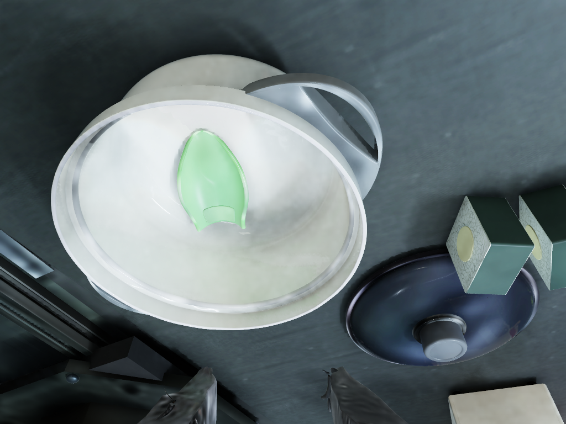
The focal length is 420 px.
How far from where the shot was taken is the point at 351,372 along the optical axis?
1.103 feet

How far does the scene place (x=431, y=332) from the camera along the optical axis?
258 mm

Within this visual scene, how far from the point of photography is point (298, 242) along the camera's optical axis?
0.707 feet

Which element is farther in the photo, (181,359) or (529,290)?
(181,359)

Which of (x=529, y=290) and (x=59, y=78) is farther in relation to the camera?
(x=529, y=290)

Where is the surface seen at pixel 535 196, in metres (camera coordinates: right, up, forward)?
(0.128, 0.008, 0.211)

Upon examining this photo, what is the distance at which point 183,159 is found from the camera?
0.648 ft

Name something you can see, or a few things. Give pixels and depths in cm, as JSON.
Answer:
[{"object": "white round container", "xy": [229, 284], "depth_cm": 21.1}, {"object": "dark blue pot lid", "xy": [378, 316], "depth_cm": 26.4}]

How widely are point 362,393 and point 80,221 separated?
0.127 meters

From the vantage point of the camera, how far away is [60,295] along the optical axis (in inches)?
11.07

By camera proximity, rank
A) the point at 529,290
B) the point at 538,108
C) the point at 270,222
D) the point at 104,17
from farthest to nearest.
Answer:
the point at 529,290, the point at 270,222, the point at 538,108, the point at 104,17

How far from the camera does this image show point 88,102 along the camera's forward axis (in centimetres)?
18.9

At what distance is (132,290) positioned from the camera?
0.191 meters

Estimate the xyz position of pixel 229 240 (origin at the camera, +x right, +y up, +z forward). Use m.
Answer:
(-0.030, -0.016, 0.231)

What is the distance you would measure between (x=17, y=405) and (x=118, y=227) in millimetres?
213

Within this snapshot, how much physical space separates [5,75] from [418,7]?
17.5 cm

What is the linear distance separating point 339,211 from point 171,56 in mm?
98

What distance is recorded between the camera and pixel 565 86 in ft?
0.590
